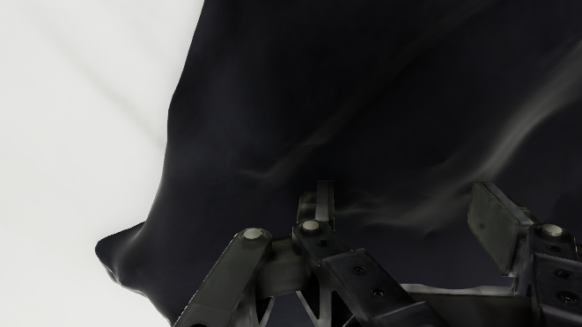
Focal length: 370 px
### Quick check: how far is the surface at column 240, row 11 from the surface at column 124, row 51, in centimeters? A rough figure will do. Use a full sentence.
The surface at column 240, row 11 and the surface at column 124, row 51 are 6 centimetres apart.

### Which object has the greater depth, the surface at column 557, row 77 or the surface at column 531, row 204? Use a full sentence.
Of the surface at column 557, row 77 and the surface at column 531, row 204, the one farther from the camera is the surface at column 531, row 204.

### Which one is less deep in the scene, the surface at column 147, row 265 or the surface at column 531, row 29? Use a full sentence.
Of the surface at column 147, row 265 and the surface at column 531, row 29, the camera is closer to the surface at column 531, row 29.

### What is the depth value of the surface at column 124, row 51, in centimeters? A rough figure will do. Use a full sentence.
The surface at column 124, row 51 has a depth from the camera of 17 centimetres.

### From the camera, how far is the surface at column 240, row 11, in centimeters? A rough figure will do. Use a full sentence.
As far as I can tell, the surface at column 240, row 11 is 13 centimetres from the camera.

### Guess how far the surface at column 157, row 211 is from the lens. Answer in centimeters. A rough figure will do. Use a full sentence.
Looking through the camera, the surface at column 157, row 211 is about 21 centimetres away.

